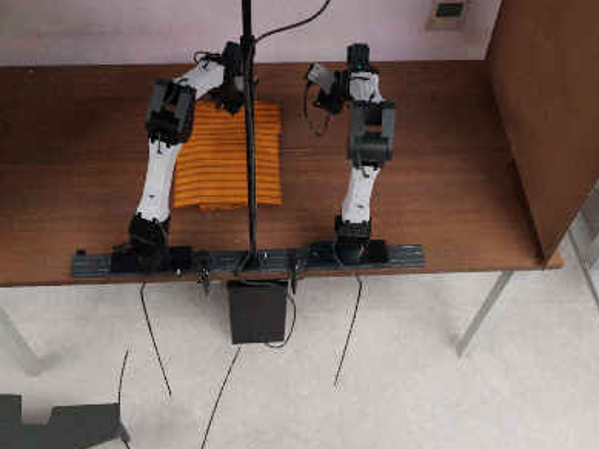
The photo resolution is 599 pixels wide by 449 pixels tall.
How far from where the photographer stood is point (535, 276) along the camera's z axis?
2510mm

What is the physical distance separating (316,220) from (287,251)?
0.445 feet

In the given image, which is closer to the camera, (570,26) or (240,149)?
(570,26)

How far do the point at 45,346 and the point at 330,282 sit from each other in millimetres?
1069

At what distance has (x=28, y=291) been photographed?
2356 millimetres

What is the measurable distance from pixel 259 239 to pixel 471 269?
1.841 ft

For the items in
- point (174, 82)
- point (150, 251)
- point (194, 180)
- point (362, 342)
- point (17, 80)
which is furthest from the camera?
point (362, 342)

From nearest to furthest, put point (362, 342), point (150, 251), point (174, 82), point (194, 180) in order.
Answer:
point (174, 82) < point (150, 251) < point (194, 180) < point (362, 342)

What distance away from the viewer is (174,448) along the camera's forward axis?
2067 mm

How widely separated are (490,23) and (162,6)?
3.389ft

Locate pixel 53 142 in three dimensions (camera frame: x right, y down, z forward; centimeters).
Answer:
(-72.5, -24.2, 181.5)

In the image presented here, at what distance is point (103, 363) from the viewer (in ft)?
7.263

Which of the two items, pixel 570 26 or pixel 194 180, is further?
pixel 194 180

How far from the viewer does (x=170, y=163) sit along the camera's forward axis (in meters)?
1.419

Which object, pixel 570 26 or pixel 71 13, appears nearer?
pixel 570 26

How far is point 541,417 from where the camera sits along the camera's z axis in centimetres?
219.2

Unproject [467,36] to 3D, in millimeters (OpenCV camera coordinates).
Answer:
(545, -614, 2027)

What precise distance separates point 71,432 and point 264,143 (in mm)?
993

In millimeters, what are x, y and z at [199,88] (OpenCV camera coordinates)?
(-232, -315, 1431)

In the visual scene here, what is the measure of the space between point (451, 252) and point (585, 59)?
571 millimetres

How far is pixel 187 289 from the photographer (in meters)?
2.395

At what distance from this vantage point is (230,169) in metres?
1.760

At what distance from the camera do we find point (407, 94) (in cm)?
200.0
